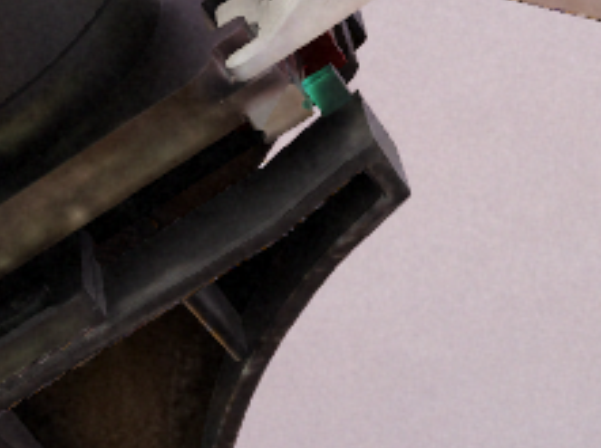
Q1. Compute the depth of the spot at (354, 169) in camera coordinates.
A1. roughly 22.7 inches

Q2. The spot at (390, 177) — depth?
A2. roughly 22.8 inches

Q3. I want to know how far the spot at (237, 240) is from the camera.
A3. roughly 22.9 inches

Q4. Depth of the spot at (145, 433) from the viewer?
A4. roughly 24.2 inches

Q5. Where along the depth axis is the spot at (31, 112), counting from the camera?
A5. roughly 23.1 inches

